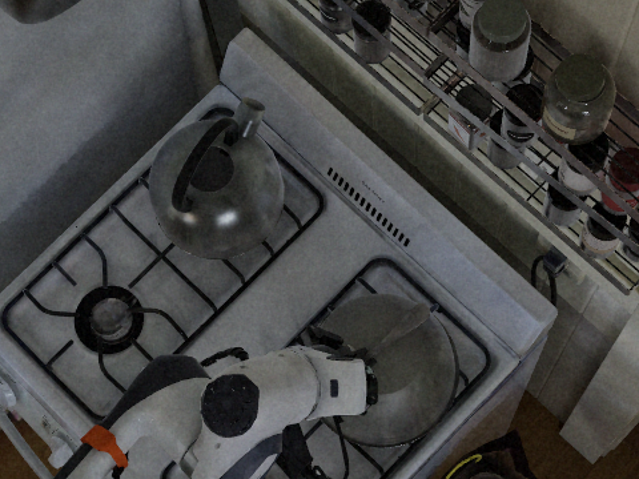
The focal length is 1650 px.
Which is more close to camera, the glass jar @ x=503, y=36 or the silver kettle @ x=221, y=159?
the glass jar
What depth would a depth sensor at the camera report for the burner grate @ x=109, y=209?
2.38 m
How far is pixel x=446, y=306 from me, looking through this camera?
2.34 m
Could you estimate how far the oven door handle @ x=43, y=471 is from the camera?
2.46 m
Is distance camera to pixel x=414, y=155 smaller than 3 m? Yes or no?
yes
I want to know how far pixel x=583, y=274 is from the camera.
2.23 m
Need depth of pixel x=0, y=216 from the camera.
2.41 m
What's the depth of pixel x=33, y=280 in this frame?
2.37 m
